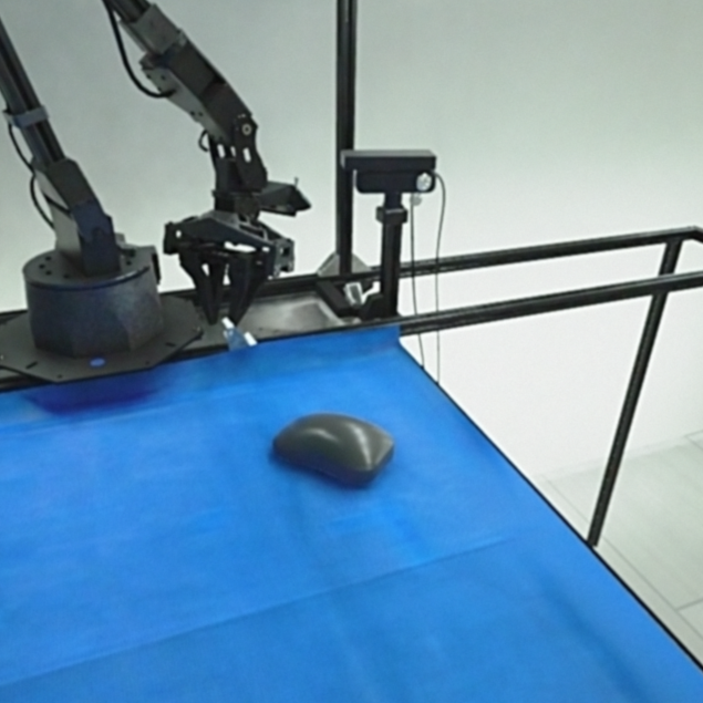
Input: From this vantage point, how far off is the mouse near <300, 443> in metres?
Output: around 0.540 m
Input: From where this photo was taken, how far away is the point at <561, 386> in metres?
Output: around 1.533 m
Input: Compute the depth of the point at <152, 143> in camera coordinates. I need it in metres.
Output: around 0.952 m
Input: Work out how far the point at <244, 576> is from the camera's viewpoint. I need it in metres.
Output: around 0.445 m
Input: Is the point at <500, 684> in excess of 0.73 m from the lens?
Output: no
Input: Please tell me the depth of the point at <70, 249> as seen from the camera. I need it in metres.
Output: around 0.621 m
Input: Which one is less deep in the scene, the point at <152, 234> or the point at <73, 416>?
Output: the point at <73, 416>
